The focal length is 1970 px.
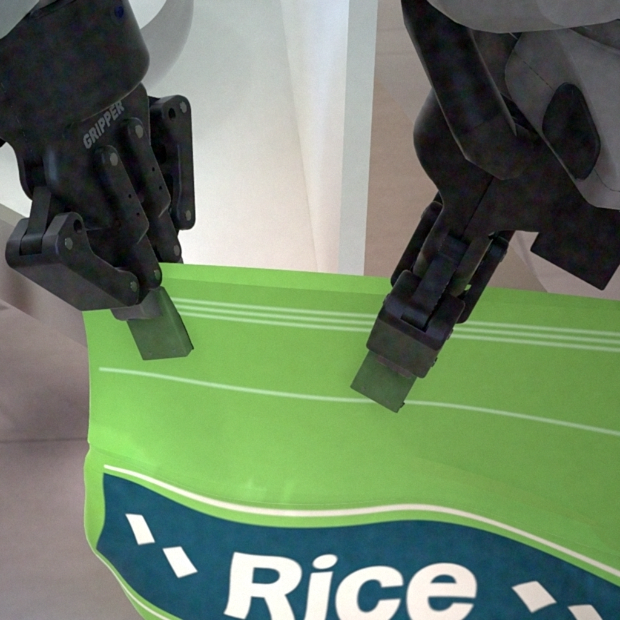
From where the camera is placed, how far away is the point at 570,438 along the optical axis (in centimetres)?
82.0

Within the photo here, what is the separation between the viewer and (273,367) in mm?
854

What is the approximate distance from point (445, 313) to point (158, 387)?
191 millimetres

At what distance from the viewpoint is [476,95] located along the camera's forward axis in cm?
66.4

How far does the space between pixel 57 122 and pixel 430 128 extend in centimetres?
14.9

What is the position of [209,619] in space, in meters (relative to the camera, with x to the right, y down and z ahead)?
(-0.046, 0.143, 0.910)

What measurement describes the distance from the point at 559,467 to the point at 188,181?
20.3cm

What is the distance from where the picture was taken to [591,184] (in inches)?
25.94

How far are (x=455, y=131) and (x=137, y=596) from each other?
355 millimetres

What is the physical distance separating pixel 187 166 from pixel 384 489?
6.51 inches

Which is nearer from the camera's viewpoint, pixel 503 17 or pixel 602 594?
pixel 503 17

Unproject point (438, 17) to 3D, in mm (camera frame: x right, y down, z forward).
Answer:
(44, -99, 668)

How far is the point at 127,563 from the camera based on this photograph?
92.9cm

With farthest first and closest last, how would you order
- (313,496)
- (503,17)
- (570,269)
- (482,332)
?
(313,496), (482,332), (570,269), (503,17)

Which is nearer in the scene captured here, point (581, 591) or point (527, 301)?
point (527, 301)

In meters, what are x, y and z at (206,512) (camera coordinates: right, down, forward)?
(-0.047, 0.092, 0.892)

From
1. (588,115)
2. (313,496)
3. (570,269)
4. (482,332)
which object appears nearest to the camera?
(588,115)

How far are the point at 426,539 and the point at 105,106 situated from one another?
0.24 m

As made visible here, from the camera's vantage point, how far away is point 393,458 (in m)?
0.86

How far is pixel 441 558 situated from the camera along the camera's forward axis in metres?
0.86

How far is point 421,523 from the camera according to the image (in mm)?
863

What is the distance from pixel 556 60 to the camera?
0.67m
